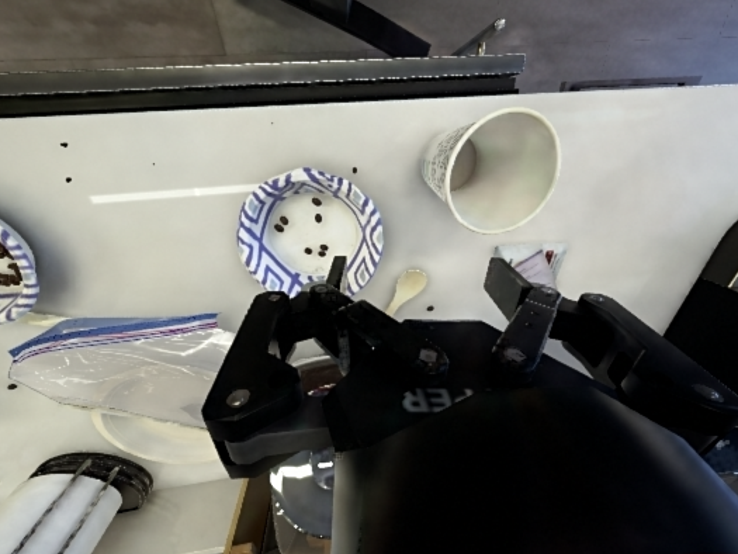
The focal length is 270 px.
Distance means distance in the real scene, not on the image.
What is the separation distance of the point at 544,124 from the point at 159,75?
361mm

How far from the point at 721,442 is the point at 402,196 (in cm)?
44.7

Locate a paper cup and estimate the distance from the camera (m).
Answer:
[498, 187], 0.252 m

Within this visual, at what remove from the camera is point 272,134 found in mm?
269

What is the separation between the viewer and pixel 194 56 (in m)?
0.902

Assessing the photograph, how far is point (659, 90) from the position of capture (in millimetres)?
277

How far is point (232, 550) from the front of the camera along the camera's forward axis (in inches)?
13.19

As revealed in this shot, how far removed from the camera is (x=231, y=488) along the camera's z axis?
1.654 ft

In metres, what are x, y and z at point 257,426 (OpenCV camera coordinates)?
(-0.027, 0.038, 0.067)

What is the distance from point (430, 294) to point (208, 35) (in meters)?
1.104

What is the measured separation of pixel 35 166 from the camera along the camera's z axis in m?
0.266

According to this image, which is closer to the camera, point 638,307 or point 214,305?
point 214,305

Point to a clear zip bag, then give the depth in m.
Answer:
(152,356), 0.308 m

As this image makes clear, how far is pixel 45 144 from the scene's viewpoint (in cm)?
25.9

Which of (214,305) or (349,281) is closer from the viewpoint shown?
(349,281)

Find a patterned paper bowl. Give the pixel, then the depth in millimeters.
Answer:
(273, 266), 312 millimeters

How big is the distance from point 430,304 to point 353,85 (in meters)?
0.286

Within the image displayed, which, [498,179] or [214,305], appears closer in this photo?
[498,179]

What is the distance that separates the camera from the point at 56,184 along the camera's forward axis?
0.274m

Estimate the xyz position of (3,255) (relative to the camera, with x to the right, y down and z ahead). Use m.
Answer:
(-0.376, -0.021, 0.296)
